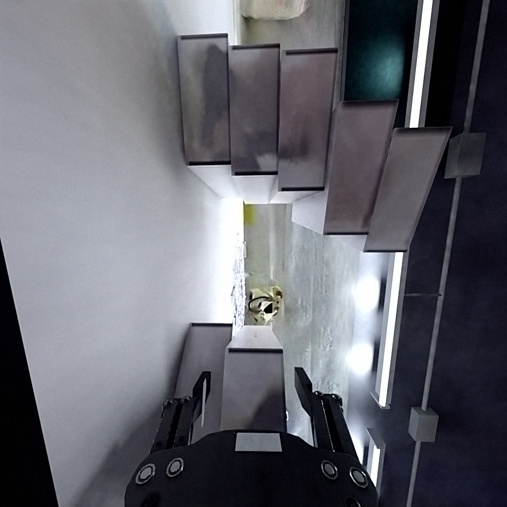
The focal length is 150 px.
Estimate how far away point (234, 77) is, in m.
0.147
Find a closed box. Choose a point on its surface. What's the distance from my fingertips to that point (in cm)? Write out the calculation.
Where the fingertips would meet: at (252, 378), depth ≈ 12.4 cm
Closed box: at (247, 357), depth ≈ 12.7 cm
Forward = object depth - fingertip depth = 12.7 - 12.4 = 0.3 cm
Right of the fingertips ≈ -0.5 cm
Down from the fingertips ≈ -1.7 cm
Straight-line distance = √(forward² + right² + down²) = √(0.3² + (-0.5)² + (-1.7)²) = 1.8 cm
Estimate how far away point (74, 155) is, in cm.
6.4
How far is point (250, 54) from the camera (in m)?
0.143
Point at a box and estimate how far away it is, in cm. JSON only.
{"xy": [369, 138], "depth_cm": 13.7}
